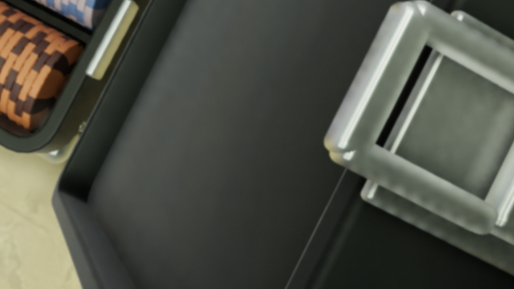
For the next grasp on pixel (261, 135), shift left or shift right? right
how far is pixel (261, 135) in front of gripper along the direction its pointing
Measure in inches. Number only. 1.3
